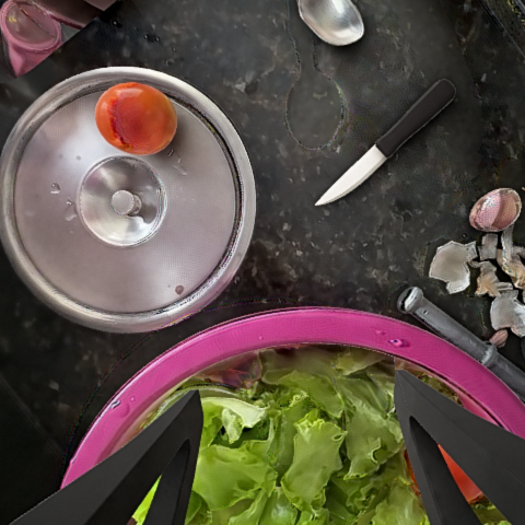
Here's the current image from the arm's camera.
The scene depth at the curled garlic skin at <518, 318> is twenty-five centimetres.
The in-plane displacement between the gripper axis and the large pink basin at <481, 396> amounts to ten centimetres right and five centimetres down.
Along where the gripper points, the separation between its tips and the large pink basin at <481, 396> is four centimetres.
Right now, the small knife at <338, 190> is eighteen centimetres from the gripper tips.
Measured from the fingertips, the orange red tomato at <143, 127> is twenty-one centimetres away.
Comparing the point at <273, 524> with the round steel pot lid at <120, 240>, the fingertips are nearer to the point at <273, 524>.
